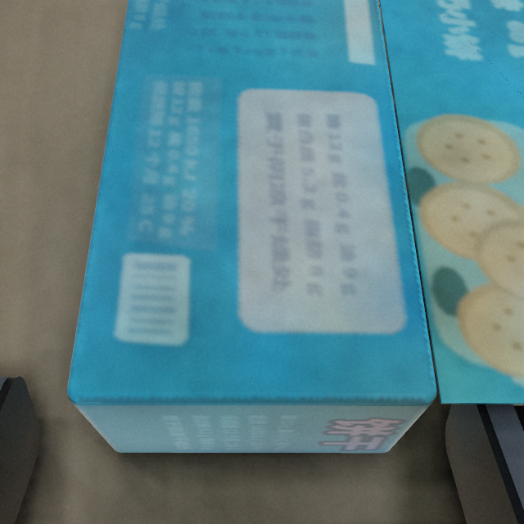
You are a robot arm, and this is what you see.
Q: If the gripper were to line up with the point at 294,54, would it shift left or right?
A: right
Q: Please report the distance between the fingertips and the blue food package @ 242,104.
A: about 2.3 in
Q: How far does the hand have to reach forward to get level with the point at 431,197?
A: about 0.5 in
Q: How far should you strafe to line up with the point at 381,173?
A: 1.1 in right
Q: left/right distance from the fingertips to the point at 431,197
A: 1.4 in right
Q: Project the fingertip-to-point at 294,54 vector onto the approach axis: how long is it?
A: about 1.8 in
